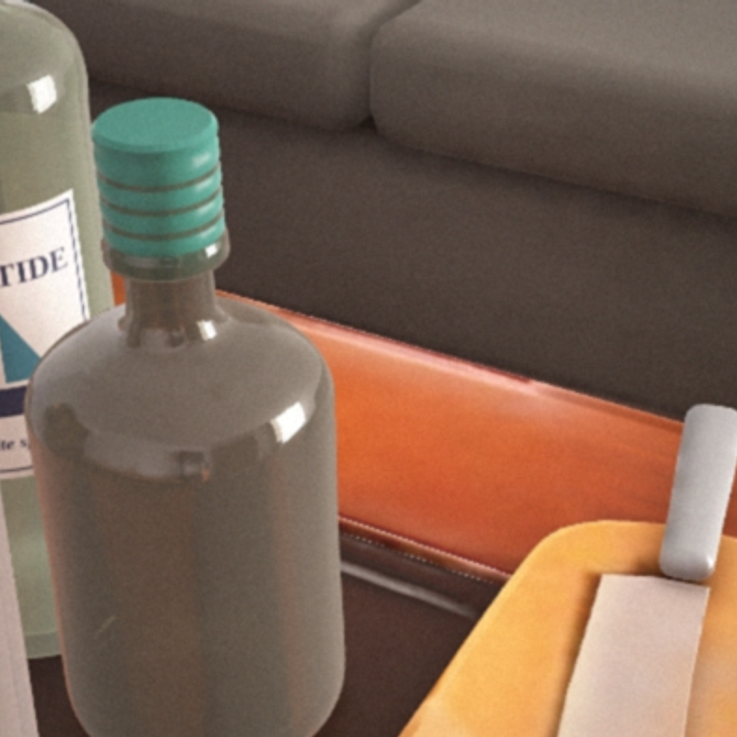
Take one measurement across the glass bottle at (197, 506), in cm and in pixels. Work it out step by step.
True size ≈ 8.8 cm
Opposite edges: (43, 521), (336, 494)
Size in the image = √((336 - 43)² + (521 - 494)²) = 294 px
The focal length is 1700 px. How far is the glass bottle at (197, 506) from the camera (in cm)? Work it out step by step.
Depth = focal length · true size / size in the image = 1700 · 8.8 / 294 = 50.9 cm
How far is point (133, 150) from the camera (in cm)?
44.4
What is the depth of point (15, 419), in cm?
53.0
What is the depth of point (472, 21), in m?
1.842
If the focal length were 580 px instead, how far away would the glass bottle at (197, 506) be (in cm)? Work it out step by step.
Depth = focal length · true size / size in the image = 580 · 8.8 / 294 = 17.4 cm
